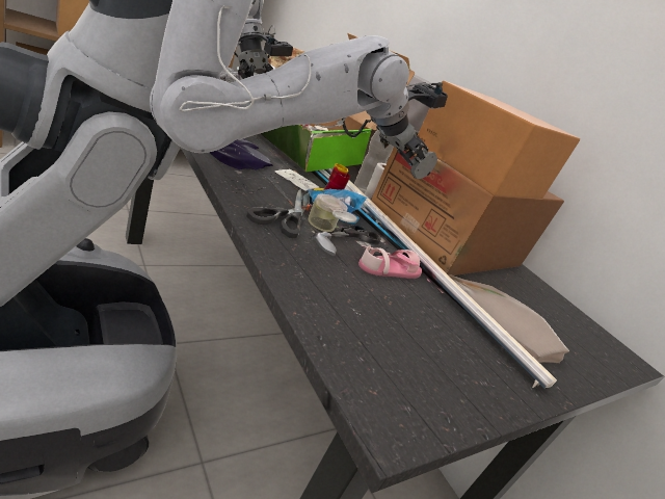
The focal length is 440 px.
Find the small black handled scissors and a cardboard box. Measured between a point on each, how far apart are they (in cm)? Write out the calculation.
Small black handled scissors: pixel (354, 230), depth ~ 98.4 cm
Cardboard box: pixel (501, 166), depth ~ 86.4 cm
Difference across the image ~ 30.3 cm
Depth difference = 98.4 - 86.4 = 12.0 cm
Straight-line distance = sqrt(difference across the image**2 + depth difference**2) = sqrt(30.3**2 + 12.0**2) = 32.6 cm
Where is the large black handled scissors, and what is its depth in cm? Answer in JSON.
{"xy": [277, 212], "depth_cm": 91.9}
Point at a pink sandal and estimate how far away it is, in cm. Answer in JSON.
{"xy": [392, 263], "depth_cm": 91.0}
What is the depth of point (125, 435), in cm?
97.0
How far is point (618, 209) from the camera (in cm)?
105.6
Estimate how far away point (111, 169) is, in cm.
80.5
